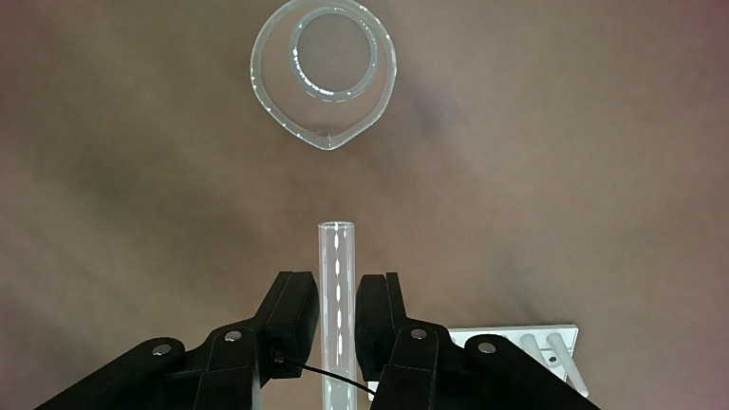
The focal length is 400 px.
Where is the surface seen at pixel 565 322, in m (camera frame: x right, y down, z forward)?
(0.213, 0.124, 0.421)

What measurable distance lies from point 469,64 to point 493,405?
0.261 m

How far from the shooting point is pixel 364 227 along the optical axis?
36.7 centimetres

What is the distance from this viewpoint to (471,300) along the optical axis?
1.334 feet

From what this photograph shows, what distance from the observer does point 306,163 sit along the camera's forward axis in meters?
0.339

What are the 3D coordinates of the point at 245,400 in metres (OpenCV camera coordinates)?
(-0.025, 0.041, 0.084)

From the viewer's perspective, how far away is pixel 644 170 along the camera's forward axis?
1.130 feet

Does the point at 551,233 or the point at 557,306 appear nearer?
the point at 551,233

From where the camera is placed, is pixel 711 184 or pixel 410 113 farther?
pixel 711 184

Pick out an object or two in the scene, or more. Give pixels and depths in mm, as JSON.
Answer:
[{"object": "glass beaker", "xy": [317, 77], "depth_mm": 306}]

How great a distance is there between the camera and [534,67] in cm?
30.6

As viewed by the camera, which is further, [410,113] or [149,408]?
[410,113]

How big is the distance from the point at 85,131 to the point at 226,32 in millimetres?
146

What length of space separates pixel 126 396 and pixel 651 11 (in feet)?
1.242

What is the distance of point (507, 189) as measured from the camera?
0.351 m

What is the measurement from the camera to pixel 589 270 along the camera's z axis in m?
0.392

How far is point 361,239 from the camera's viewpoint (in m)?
0.373

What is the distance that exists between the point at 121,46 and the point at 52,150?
114 millimetres
